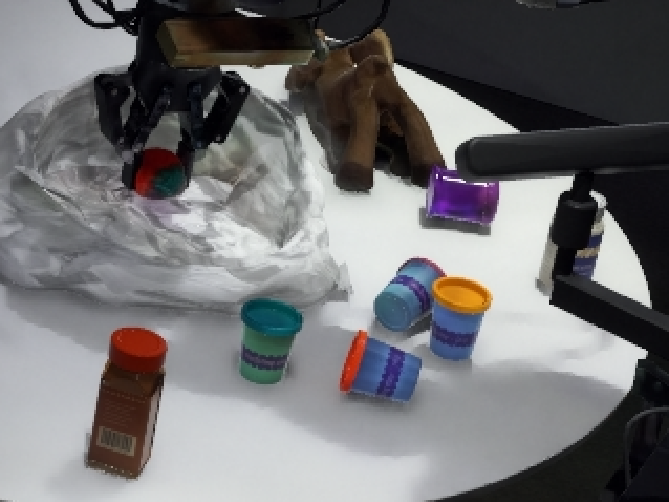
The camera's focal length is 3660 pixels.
Tell me how far it is between the purple container at [445, 190] and the red strawberry at [154, 181]. Round it.
0.3 m
If I'm looking through this camera, how far away is the blue container at [409, 301]? Round it.
3.1 m
How far from the camera would you say the brown spice container at [108, 446] is? Round it.
2.8 m
Estimate depth: the red strawberry at [154, 181]. Round it.
3.1 m
Tell me the distance from the camera to the spot at [152, 358]. Round it.
2.7 m
